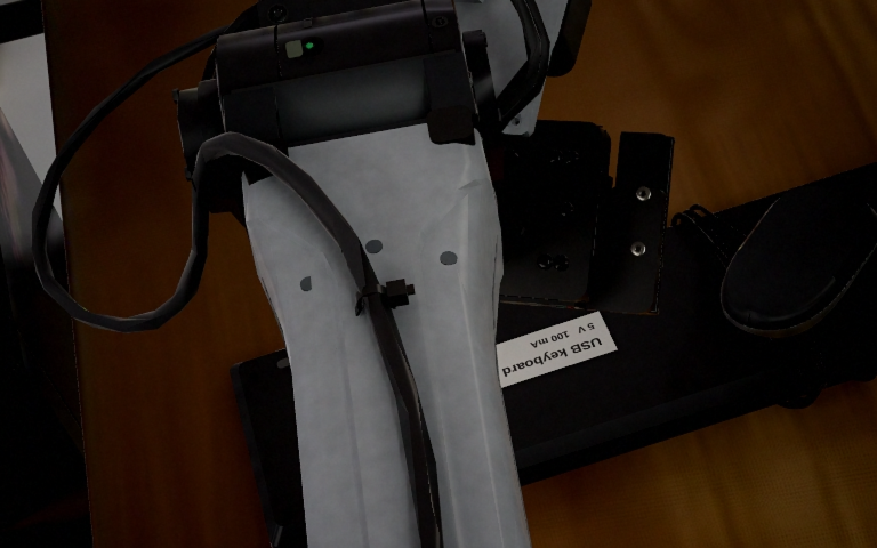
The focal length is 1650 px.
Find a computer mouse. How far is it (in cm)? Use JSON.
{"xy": [802, 271], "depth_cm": 83.3}
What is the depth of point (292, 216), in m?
0.40
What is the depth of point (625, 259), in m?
0.60
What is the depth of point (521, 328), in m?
0.89
